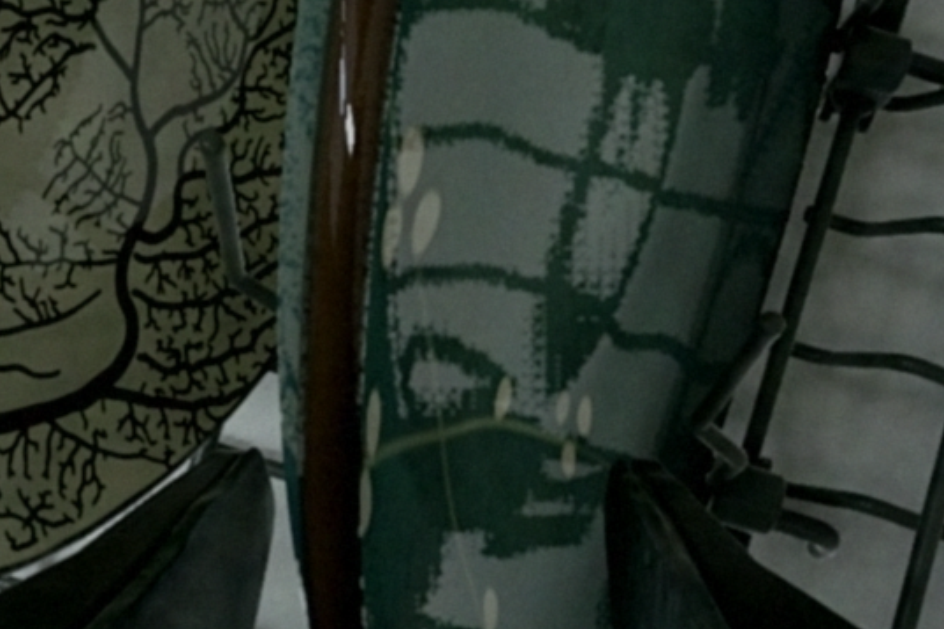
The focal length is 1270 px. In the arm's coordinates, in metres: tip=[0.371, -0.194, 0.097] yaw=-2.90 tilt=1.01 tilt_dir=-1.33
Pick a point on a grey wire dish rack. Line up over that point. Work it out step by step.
Grey wire dish rack: pixel (869, 21)
Spot straight below the gripper: (441, 439)
Offset right in the picture ≈ 0.087 m
Offset up in the picture ≈ 0.095 m
Picture right, in the arm's axes = (cos(yaw), sin(yaw)) = (cos(-2.90), sin(-2.90)) = (-0.971, -0.239)
Picture up, in the arm's axes = (-sin(yaw), cos(yaw)) = (0.239, -0.971)
Move = offset right · picture right + offset up · picture up = 0.087 · (-0.971, -0.239) + 0.095 · (0.239, -0.971) = (-0.062, -0.113) m
New position = tip + move = (0.371, -0.194) + (-0.062, -0.113) = (0.309, -0.307) m
Length of the move = √((-0.062)² + (-0.113)²) = 0.129 m
Lined up to begin with (within 0.02 m)? 0.129 ≥ 0.02, so no
